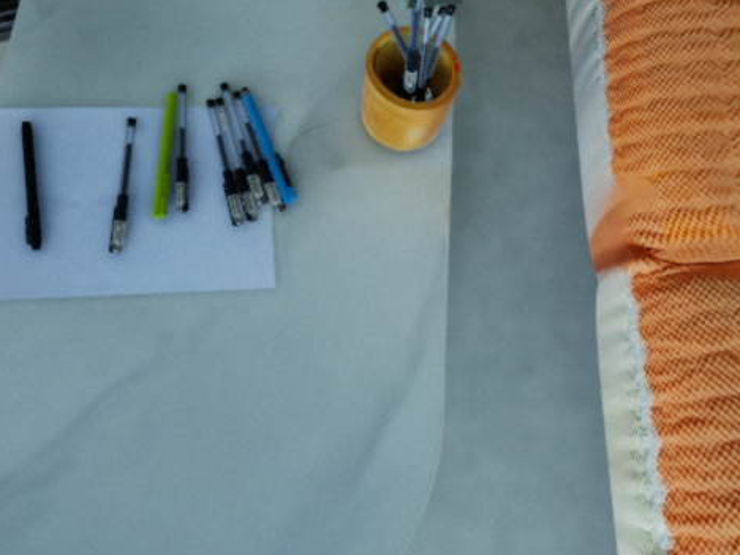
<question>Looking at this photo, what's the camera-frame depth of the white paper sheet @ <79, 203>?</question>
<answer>787 millimetres</answer>
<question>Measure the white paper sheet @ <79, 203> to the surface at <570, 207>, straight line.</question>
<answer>847 millimetres</answer>
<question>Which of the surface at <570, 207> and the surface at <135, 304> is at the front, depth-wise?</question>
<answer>the surface at <135, 304></answer>
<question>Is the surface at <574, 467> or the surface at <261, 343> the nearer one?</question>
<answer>the surface at <261, 343></answer>
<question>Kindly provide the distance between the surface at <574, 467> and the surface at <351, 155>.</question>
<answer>693 millimetres</answer>
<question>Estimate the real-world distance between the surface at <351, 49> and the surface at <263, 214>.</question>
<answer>226 millimetres</answer>
